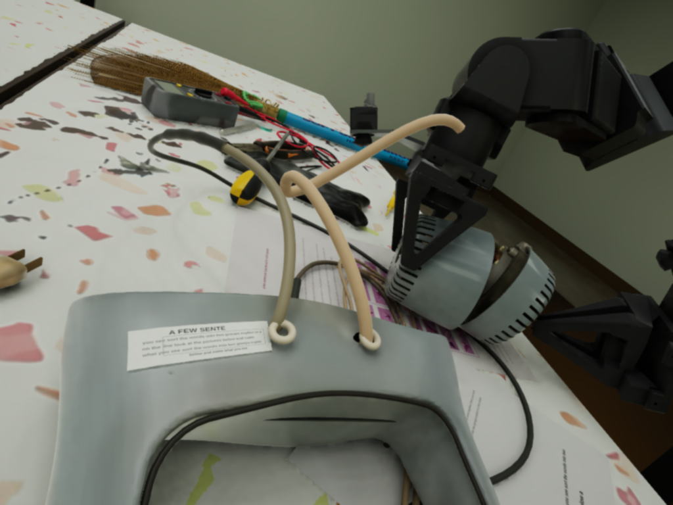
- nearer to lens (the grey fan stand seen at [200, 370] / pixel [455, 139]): the grey fan stand seen at [200, 370]
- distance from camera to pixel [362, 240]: 51.6 cm
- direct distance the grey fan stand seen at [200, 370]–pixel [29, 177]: 30.4 cm
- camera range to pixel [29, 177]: 35.7 cm
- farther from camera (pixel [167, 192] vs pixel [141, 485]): pixel [167, 192]
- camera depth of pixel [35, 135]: 42.1 cm
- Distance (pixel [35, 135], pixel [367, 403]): 43.3 cm
